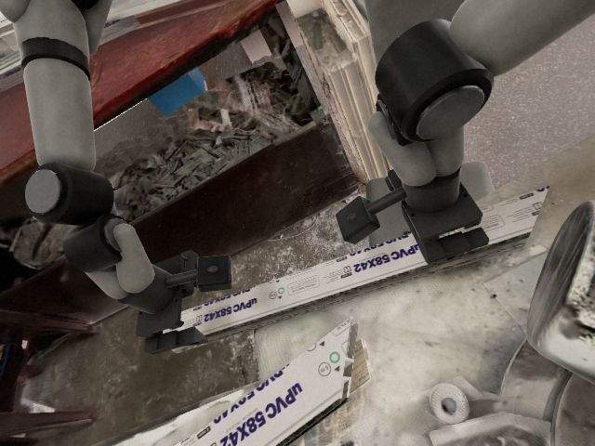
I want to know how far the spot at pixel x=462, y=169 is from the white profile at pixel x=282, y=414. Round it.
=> 117 cm
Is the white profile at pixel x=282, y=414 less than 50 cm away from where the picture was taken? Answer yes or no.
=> yes
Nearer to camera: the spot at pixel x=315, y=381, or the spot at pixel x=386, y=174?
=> the spot at pixel x=315, y=381
